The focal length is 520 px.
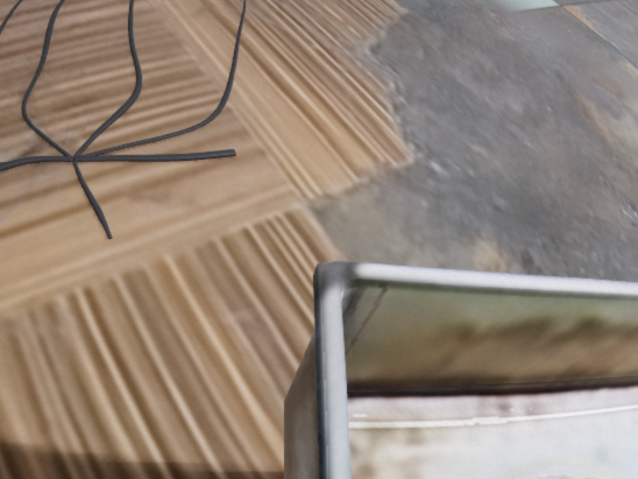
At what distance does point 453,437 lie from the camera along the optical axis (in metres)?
0.161

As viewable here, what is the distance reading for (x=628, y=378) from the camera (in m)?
0.184

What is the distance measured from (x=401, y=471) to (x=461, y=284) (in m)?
0.074

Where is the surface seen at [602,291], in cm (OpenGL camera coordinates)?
(7.4, -1.4, -12.2)

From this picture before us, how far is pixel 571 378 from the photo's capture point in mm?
172

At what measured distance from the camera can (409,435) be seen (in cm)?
15.8

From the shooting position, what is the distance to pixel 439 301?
11.5 centimetres

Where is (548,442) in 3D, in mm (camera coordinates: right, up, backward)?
(85, -74, -168)

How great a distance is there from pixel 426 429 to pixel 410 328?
0.184 feet

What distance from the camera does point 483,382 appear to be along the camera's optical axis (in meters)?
0.164

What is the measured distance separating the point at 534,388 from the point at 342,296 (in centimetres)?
11.2

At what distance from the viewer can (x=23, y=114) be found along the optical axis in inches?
18.54

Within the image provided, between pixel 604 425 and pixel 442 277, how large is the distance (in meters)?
0.129

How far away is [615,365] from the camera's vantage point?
0.169m

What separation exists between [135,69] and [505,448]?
21.65 inches

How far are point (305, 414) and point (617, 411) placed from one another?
14.5cm

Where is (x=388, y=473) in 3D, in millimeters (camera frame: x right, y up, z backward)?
(22, -72, -149)

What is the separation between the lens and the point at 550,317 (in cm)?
12.9
